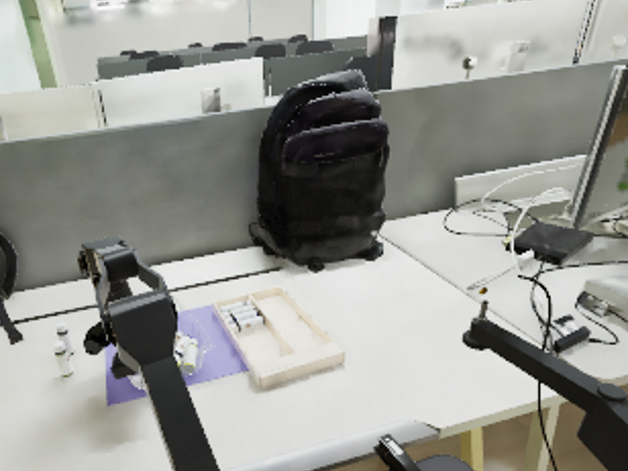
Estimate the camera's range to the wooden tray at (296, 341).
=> Measured from the camera, the wooden tray at (296, 341) is 924mm away.
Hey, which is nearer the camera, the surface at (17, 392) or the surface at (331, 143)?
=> In this photo, of the surface at (17, 392) and the surface at (331, 143), the one closer to the camera is the surface at (17, 392).
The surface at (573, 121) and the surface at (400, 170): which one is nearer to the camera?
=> Between the surface at (573, 121) and the surface at (400, 170), the one closer to the camera is the surface at (400, 170).
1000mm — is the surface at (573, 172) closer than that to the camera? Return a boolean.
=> false
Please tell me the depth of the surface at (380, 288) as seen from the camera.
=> In camera coordinates, the surface at (380, 288) has a depth of 1138mm.
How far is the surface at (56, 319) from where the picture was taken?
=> Judging by eye, the surface at (56, 319) is 961mm from the camera.
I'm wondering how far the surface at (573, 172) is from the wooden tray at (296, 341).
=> The distance separating the wooden tray at (296, 341) and the surface at (573, 172) is roughly 1286mm.
